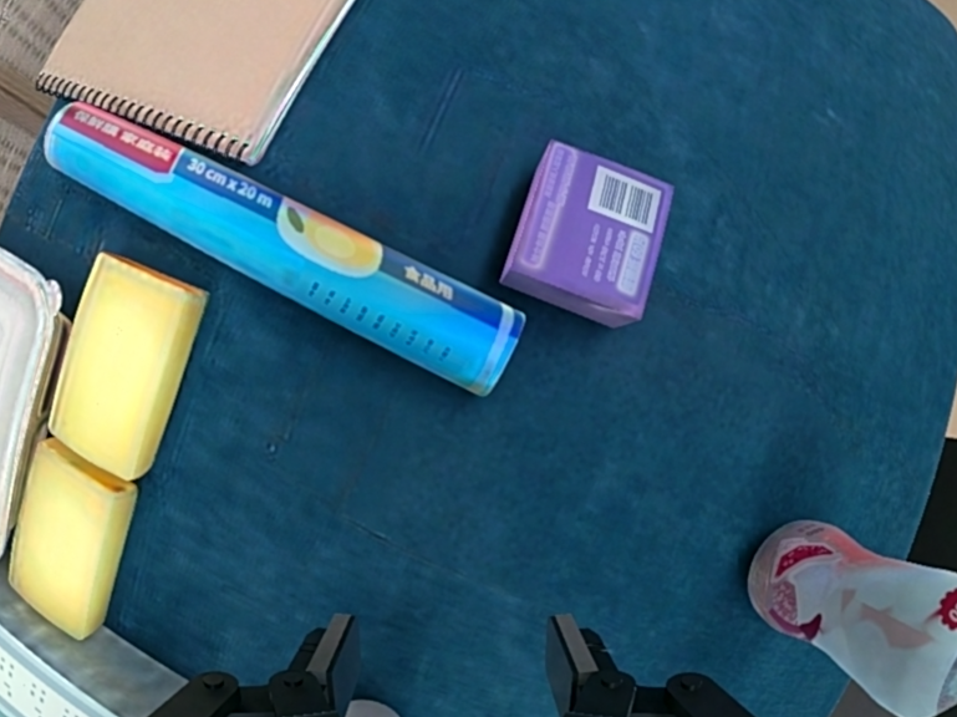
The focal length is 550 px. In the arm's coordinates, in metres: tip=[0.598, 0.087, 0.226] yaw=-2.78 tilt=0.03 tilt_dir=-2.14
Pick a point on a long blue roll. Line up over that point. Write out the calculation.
Long blue roll: pixel (238, 225)
Where the gripper would land: (448, 525)
Offset right in the image ≈ -0.102 m
Offset up in the image ≈ 0.152 m
Image right, in the arm's axes = (cos(yaw), sin(yaw)) = (cos(-2.78), sin(-2.78)) = (-0.935, -0.354)
Image up, in the arm's axes = (-sin(yaw), cos(yaw)) = (0.354, -0.935)
Move = offset right × image right + offset up × image up = -0.102 × (-0.935, -0.354) + 0.152 × (0.354, -0.935) = (0.149, -0.106) m
Target = tip + move = (0.598, 0.087) + (0.149, -0.106) = (0.747, -0.019) m
Distance to move = √(0.149² + (-0.106)²) = 0.183 m
Lined up to begin with (within 0.02 m)? 0.183 ≥ 0.02, so no
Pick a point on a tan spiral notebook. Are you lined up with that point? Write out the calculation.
Tan spiral notebook: pixel (225, 79)
Where the gripper would land: (448, 525)
Offset right in the image ≈ -0.136 m
Offset up in the image ≈ 0.256 m
Image right, in the arm's axes = (cos(yaw), sin(yaw)) = (cos(-2.78), sin(-2.78)) = (-0.935, -0.354)
Image up, in the arm's axes = (-sin(yaw), cos(yaw)) = (0.354, -0.935)
Move = offset right × image right + offset up × image up = -0.136 × (-0.935, -0.354) + 0.256 × (0.354, -0.935) = (0.218, -0.191) m
Target = tip + move = (0.598, 0.087) + (0.218, -0.191) = (0.816, -0.104) m
Distance to move = √(0.218² + (-0.191)²) = 0.290 m
Lined up (within 0.02 m)? 0.290 ≥ 0.02, so no
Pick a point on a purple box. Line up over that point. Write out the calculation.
Purple box: pixel (554, 253)
Where the gripper would land: (448, 525)
Offset right in the image ≈ 0.048 m
Offset up in the image ≈ 0.139 m
Image right, in the arm's axes = (cos(yaw), sin(yaw)) = (cos(-2.78), sin(-2.78)) = (-0.935, -0.354)
Image up, in the arm's axes = (-sin(yaw), cos(yaw)) = (0.354, -0.935)
Move = offset right × image right + offset up × image up = 0.048 × (-0.935, -0.354) + 0.139 × (0.354, -0.935) = (0.004, -0.147) m
Target = tip + move = (0.598, 0.087) + (0.004, -0.147) = (0.602, -0.060) m
Distance to move = √(0.004² + (-0.147)²) = 0.147 m
Lined up to begin with (within 0.02 m)? 0.147 ≥ 0.02, so no
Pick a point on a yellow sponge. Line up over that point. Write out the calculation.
Yellow sponge: pixel (91, 412)
Where the gripper would land: (448, 525)
Offset right in the image ≈ -0.192 m
Offset up in the image ≈ 0.057 m
Image right, in the arm's axes = (cos(yaw), sin(yaw)) = (cos(-2.78), sin(-2.78)) = (-0.935, -0.354)
Image up, in the arm's axes = (-sin(yaw), cos(yaw)) = (0.354, -0.935)
Move = offset right × image right + offset up × image up = -0.192 × (-0.935, -0.354) + 0.057 × (0.354, -0.935) = (0.200, 0.015) m
Target = tip + move = (0.598, 0.087) + (0.200, 0.015) = (0.798, 0.102) m
Distance to move = √(0.200² + 0.015²) = 0.201 m
Lined up to begin with (within 0.02 m)? 0.201 ≥ 0.02, so no
